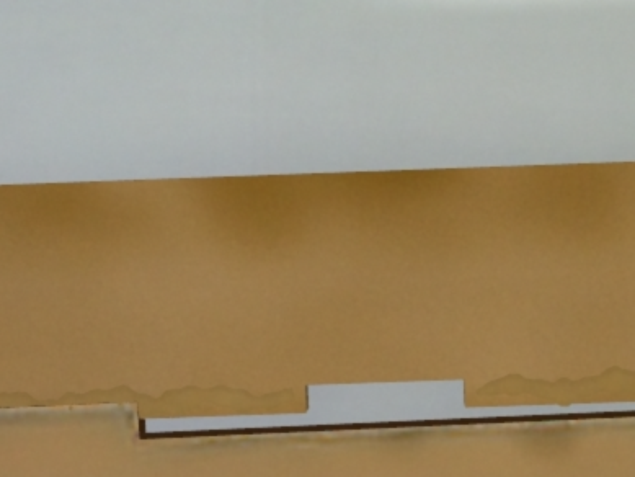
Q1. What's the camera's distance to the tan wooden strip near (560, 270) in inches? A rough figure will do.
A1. 4 inches

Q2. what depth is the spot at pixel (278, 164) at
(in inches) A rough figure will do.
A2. 4 inches

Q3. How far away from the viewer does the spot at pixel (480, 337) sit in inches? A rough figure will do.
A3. 4 inches

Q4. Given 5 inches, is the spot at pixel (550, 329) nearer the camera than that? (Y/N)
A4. Y

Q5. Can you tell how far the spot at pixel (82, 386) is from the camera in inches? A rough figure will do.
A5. 4 inches

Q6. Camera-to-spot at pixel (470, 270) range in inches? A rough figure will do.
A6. 4 inches

